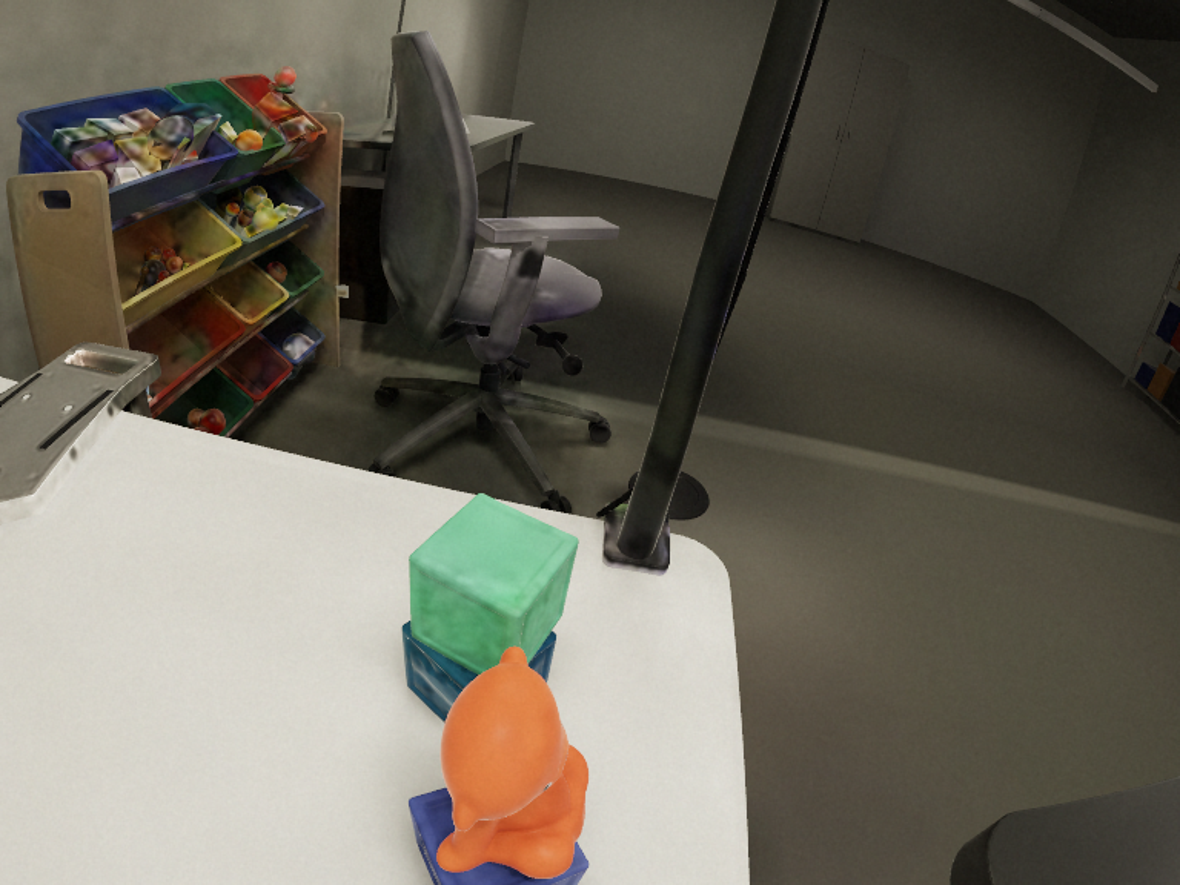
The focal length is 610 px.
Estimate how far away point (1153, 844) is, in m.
0.14
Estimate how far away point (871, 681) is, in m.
1.09
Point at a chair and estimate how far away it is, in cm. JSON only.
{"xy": [435, 195], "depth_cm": 107.3}
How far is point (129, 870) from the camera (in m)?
0.17
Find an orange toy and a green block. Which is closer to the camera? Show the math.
Orange toy: at (536, 818), depth: about 18.4 cm
Green block: at (501, 586), depth: about 23.6 cm
Depths: 18.4 < 23.6
Closer: orange toy
